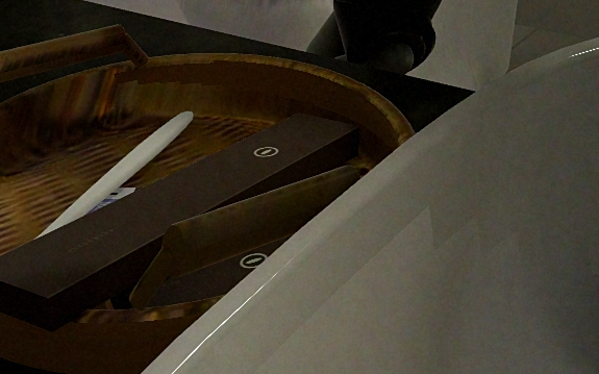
- Do you think the spot at pixel (x=474, y=10) or the spot at pixel (x=154, y=317) is closer to the camera?
= spot at pixel (x=154, y=317)
- What's the depth to the spot at pixel (x=429, y=268) in cm? Digits only.
= 33.3
- From where the camera sits, does the spot at pixel (x=582, y=101) lie nearer than the spot at pixel (x=389, y=9)?
= yep
- Estimate how far from the lens the spot at pixel (x=154, y=172) is. (in cm) Digits only.
= 56.2
- how far away is the spot at pixel (x=84, y=287) from the camera in this shot
(in cm) Digits only.
= 42.3
